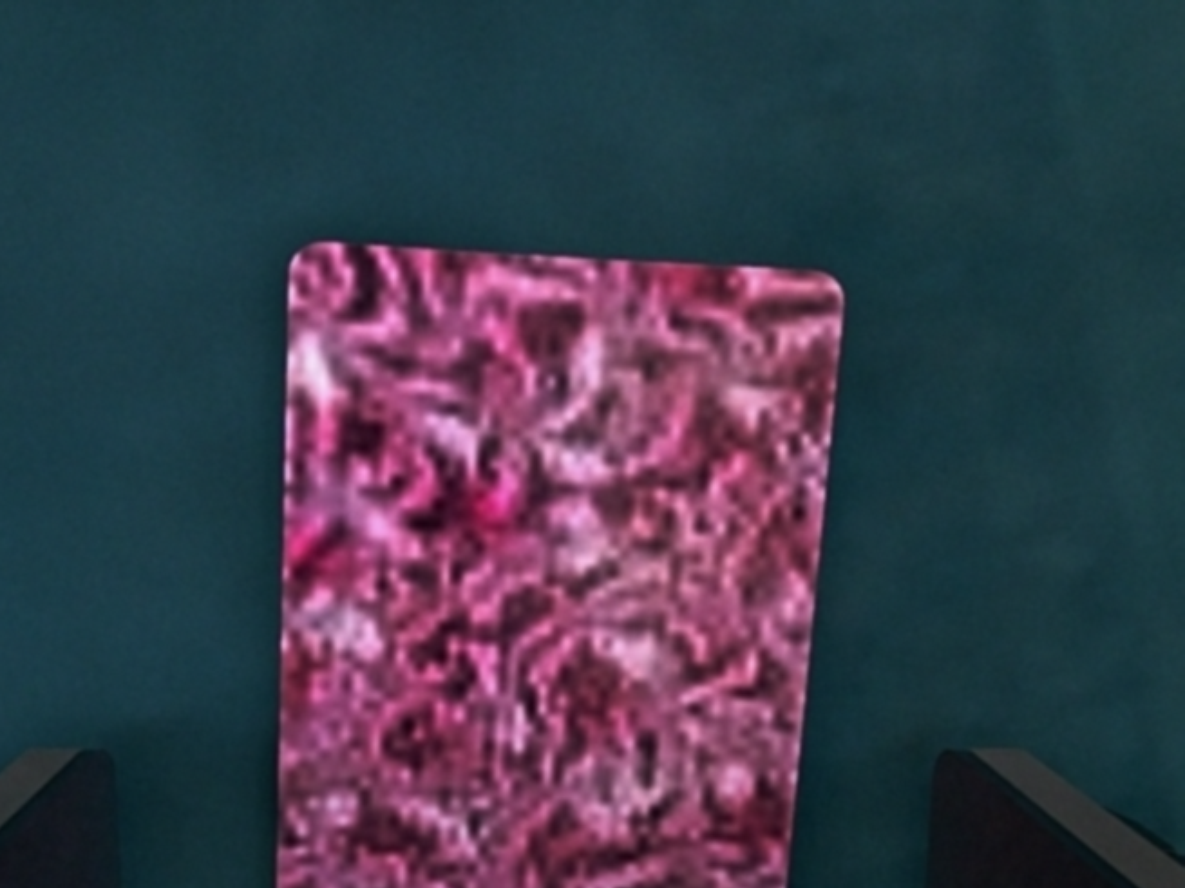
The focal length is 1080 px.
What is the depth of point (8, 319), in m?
0.110
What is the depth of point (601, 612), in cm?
11.5
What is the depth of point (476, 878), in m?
0.120
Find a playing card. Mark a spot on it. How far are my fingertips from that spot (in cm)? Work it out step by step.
Where the fingertips would meet: at (522, 822), depth ≈ 11.2 cm
Playing card: at (496, 675), depth ≈ 11.6 cm
Ahead = object depth - fingertip depth = 11.6 - 11.2 = 0.4 cm
Right of the fingertips ≈ -0.3 cm
Down from the fingertips ≈ -1.5 cm
Straight-line distance = sqrt(ahead^2 + right^2 + down^2) = sqrt(0.4^2 + (-0.3)^2 + (-1.5)^2) = 1.6 cm
